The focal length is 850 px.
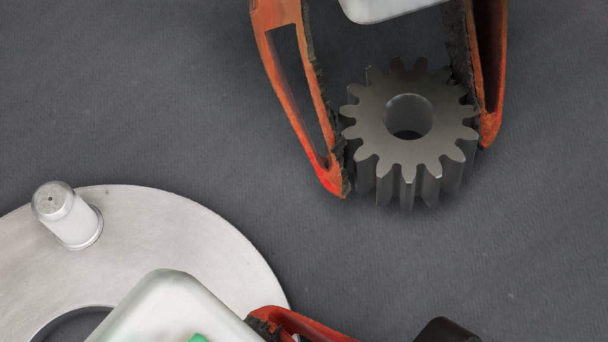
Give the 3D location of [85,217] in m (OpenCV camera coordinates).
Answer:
(-0.072, 0.015, 0.278)

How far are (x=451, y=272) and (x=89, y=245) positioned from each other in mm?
122

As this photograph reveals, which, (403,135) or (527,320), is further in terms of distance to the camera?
(403,135)

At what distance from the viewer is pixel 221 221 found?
286 mm

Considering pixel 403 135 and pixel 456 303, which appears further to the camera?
pixel 403 135

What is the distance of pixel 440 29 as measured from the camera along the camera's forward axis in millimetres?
317

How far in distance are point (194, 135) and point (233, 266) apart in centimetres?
5.7

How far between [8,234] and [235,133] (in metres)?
0.086

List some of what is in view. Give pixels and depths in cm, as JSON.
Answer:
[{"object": "gear", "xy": [385, 160], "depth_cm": 24.7}]

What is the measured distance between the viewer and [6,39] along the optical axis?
0.335m

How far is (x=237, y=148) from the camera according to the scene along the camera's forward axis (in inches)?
12.04

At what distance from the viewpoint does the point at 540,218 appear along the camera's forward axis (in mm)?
284

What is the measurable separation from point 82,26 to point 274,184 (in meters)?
0.105

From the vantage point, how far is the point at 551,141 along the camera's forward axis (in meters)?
0.294

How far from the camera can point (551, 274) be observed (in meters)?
0.276

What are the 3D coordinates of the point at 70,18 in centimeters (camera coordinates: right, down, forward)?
(-9.2, -6.0, 33.6)

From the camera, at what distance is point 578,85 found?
302mm

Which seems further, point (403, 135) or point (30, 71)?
point (30, 71)
